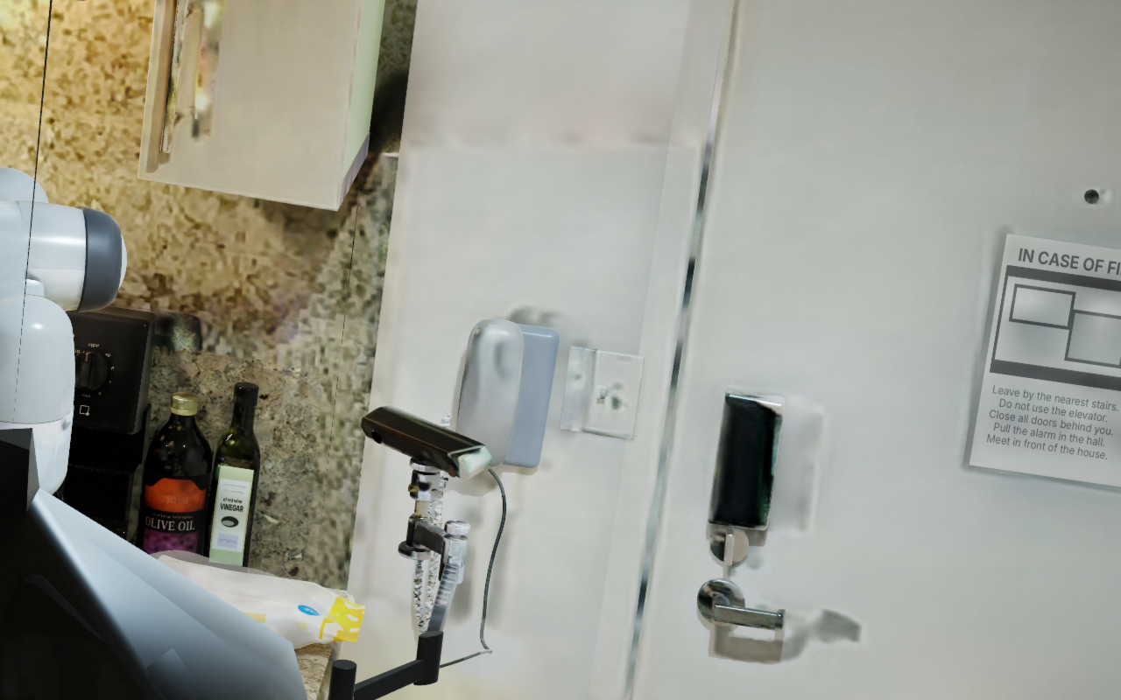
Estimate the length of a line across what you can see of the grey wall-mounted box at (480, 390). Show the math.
Physical size: about 7.3 cm
Edge pixels: (460, 388), (518, 396)
Size in the image = sqrt((518 - 460)^2 + (396 - 388)^2) = 59 px
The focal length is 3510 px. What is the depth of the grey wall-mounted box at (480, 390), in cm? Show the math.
Distance from the camera = focal length * physical size / size in the image = 3510 * 7.3 / 59 = 434.3 cm
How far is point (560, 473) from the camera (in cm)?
449.3
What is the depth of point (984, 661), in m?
4.519
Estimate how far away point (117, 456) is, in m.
4.451
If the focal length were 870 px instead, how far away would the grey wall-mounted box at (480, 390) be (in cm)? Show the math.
Distance from the camera = focal length * physical size / size in the image = 870 * 7.3 / 59 = 107.6 cm
